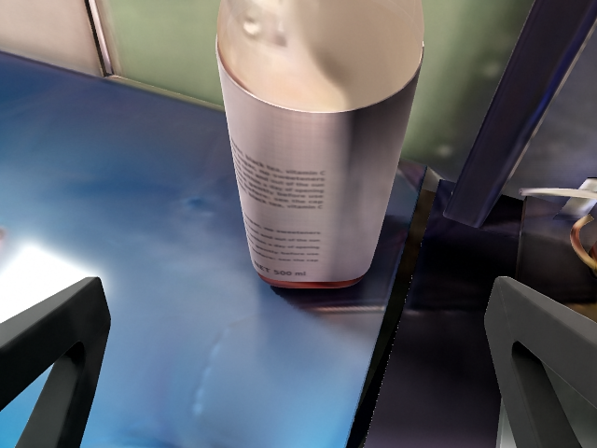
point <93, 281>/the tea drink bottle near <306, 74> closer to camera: Point <93, 281>
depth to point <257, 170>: 171 mm
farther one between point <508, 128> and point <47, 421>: Point <508, 128>
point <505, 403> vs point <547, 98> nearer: Point <505, 403>
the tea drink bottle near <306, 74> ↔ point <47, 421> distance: 100 mm
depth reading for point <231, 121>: 165 mm
